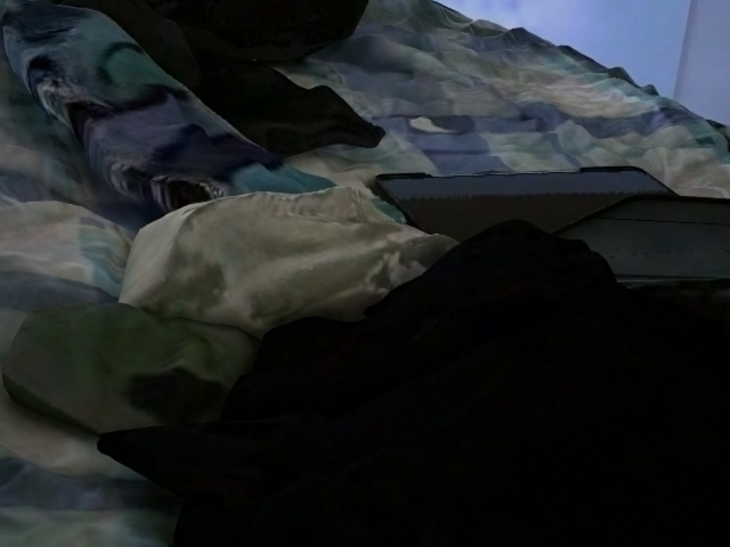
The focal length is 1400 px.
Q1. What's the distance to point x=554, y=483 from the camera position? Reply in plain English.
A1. Relative to the camera, point x=554, y=483 sits at a depth of 63.2 centimeters.

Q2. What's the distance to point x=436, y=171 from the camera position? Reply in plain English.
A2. Relative to the camera, point x=436, y=171 sits at a depth of 134.0 centimeters.

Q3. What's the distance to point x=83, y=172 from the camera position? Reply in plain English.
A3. Relative to the camera, point x=83, y=172 sits at a depth of 113.9 centimeters.

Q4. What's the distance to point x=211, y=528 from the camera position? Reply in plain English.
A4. Relative to the camera, point x=211, y=528 sits at a depth of 63.3 centimeters.

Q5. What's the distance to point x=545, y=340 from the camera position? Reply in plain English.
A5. Relative to the camera, point x=545, y=340 sits at a depth of 67.7 centimeters.

